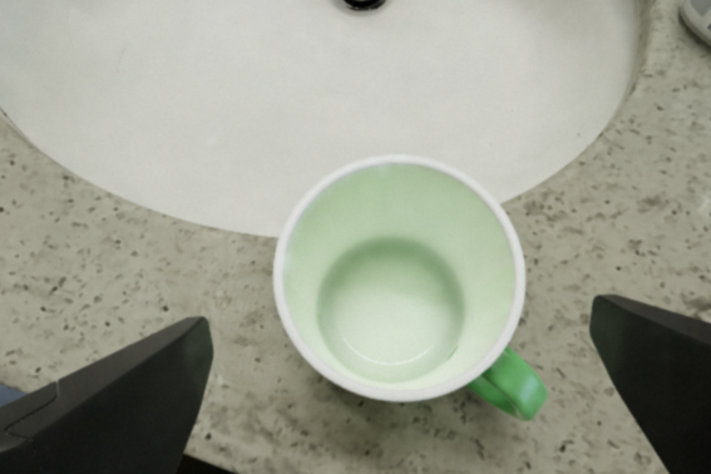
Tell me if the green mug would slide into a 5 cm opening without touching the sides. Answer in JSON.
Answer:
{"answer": false}
